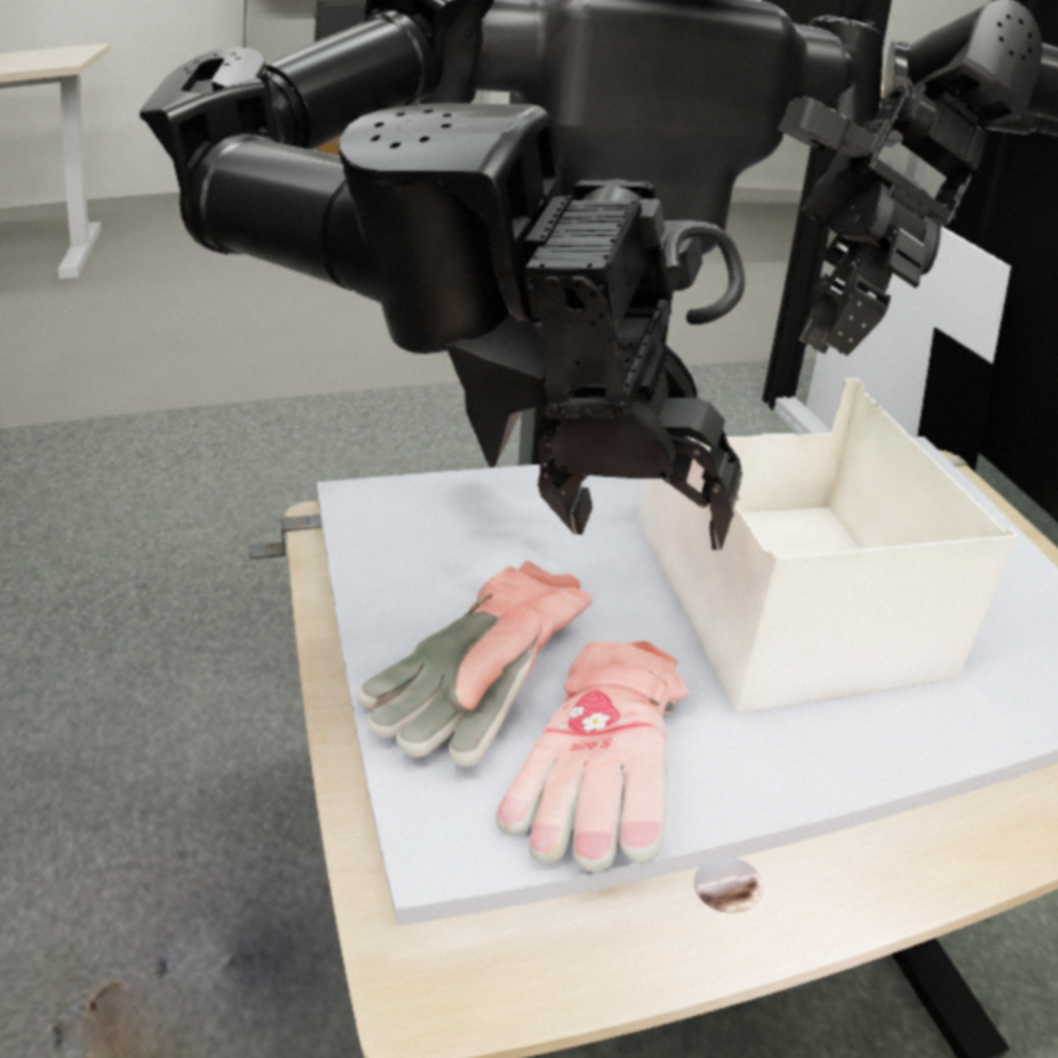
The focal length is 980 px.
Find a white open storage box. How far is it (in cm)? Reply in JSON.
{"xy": [783, 605], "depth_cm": 67.8}
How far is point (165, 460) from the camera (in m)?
2.040
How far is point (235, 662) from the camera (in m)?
1.553
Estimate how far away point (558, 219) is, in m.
0.481
